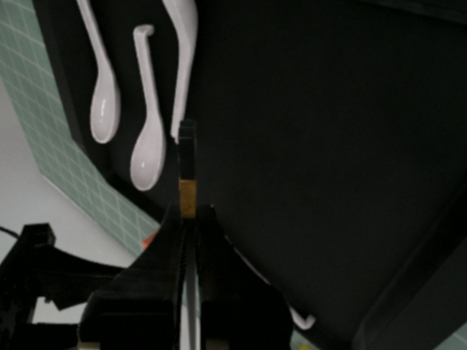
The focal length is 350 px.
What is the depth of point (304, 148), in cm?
23.6
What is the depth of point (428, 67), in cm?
16.3
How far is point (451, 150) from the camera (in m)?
0.174
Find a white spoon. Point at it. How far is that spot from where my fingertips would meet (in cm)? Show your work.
Where the fingertips would meet: pixel (191, 224), depth: about 16.0 cm
White spoon: pixel (100, 112), depth: about 37.8 cm
Ahead = object depth - fingertip depth = 37.8 - 16.0 = 21.8 cm
Right of the fingertips: about -10.3 cm
Down from the fingertips: about -10.8 cm
Distance = sqrt(ahead^2 + right^2 + down^2) = sqrt(21.8^2 + (-10.3)^2 + (-10.8)^2) = 26.4 cm
